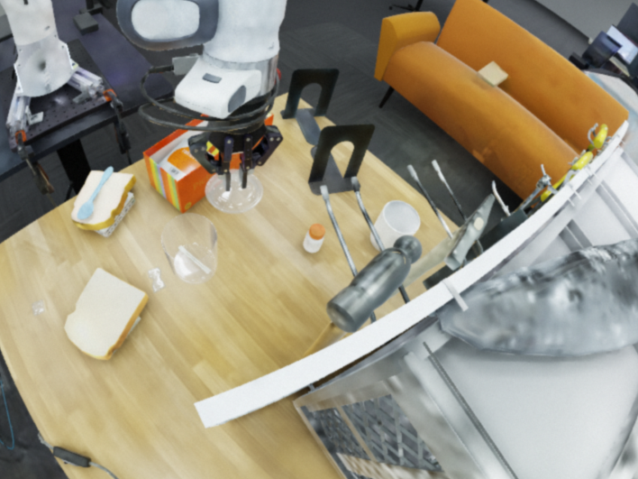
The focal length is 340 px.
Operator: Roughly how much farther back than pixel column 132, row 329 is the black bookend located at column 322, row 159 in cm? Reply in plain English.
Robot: That's about 18.8 centimetres.
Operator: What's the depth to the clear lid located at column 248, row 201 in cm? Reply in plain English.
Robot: It's 51.5 centimetres away.
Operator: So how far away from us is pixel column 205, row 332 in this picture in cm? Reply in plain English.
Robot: That's 52.5 centimetres.
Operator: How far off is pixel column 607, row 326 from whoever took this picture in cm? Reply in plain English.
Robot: Depth: 18.7 centimetres.
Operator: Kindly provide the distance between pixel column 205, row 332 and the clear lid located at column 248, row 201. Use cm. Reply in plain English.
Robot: Looks like 22.4 centimetres.
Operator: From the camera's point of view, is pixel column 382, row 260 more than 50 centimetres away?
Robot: No
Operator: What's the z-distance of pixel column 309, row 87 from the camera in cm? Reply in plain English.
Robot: Its depth is about 215.6 centimetres.
